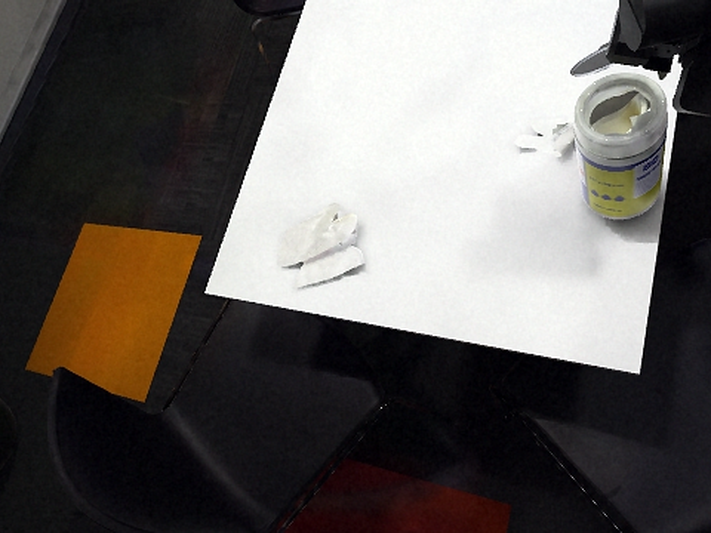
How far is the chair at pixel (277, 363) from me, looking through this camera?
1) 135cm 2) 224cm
1
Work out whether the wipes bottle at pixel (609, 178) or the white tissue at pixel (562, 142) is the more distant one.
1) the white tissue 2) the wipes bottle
1
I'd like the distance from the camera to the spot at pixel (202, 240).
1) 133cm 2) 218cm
2
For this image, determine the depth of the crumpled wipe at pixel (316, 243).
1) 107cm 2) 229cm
1
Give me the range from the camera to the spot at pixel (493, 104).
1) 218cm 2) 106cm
2
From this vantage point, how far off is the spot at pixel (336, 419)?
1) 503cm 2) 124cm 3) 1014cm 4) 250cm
2
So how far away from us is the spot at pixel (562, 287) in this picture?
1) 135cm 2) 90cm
2
